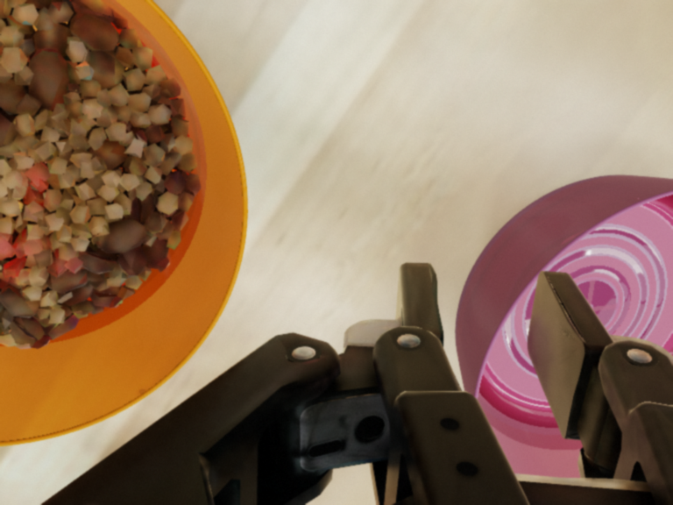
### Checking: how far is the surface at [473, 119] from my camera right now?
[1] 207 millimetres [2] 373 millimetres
1

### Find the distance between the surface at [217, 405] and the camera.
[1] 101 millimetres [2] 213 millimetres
1

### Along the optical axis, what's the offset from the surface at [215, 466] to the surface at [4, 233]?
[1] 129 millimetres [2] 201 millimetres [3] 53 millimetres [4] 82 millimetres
4

